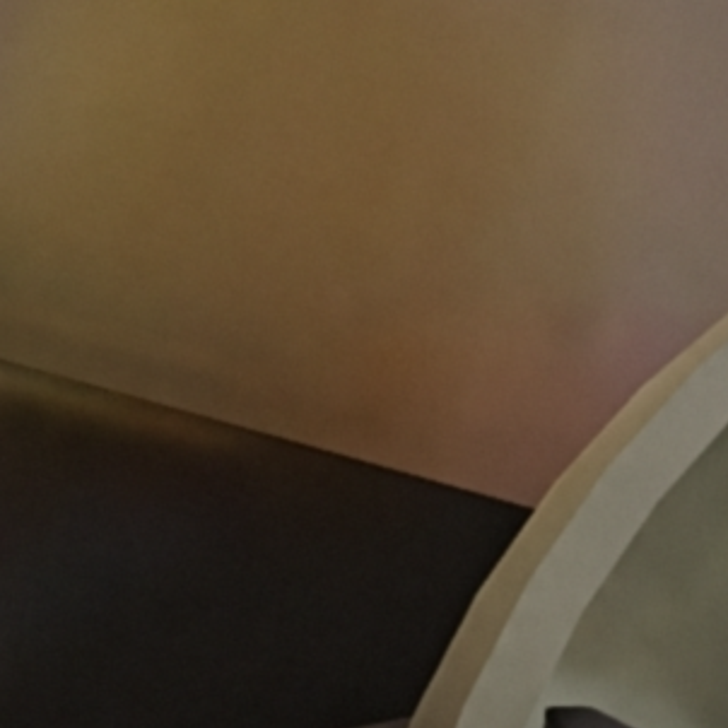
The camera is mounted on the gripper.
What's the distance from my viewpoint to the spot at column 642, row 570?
11.3 centimetres
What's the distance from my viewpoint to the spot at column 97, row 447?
28.7 centimetres
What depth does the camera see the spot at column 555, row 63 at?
30.7 centimetres
